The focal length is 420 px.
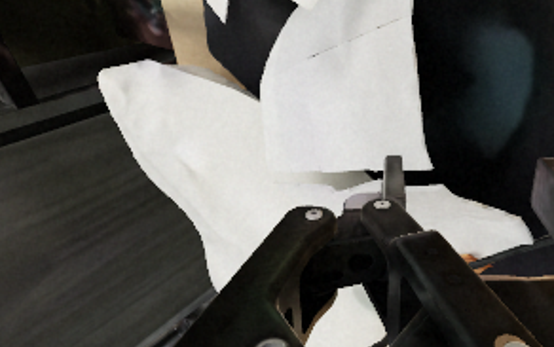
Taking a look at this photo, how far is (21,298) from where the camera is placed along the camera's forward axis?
29.83 inches

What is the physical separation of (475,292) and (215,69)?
1.420 ft

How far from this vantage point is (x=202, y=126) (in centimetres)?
43.8

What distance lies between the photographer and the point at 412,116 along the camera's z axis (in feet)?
0.592

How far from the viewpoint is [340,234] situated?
11.3 cm

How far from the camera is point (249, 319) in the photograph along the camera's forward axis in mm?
83

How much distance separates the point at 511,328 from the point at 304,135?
217mm

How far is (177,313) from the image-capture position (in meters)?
0.888

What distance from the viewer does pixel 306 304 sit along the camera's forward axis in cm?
11.7

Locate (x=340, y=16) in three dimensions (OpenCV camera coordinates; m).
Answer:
(0.039, -0.092, 0.235)

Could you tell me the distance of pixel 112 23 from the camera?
3.890 feet

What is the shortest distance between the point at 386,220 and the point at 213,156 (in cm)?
35.4

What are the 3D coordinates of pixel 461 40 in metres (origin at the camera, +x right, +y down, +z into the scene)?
(0.112, -0.080, 0.225)

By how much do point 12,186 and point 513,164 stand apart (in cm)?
71.1

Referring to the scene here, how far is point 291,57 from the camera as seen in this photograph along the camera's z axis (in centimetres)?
29.3

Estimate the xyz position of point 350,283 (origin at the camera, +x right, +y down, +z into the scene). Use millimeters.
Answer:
(22, 30, 117)
